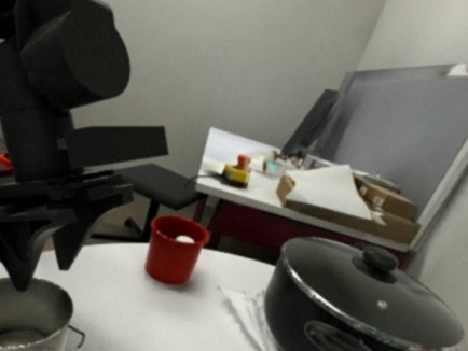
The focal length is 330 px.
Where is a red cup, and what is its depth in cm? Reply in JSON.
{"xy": [177, 255], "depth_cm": 49.1}
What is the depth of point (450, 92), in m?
1.191
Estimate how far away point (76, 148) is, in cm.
22.2
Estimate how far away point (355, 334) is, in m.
0.357
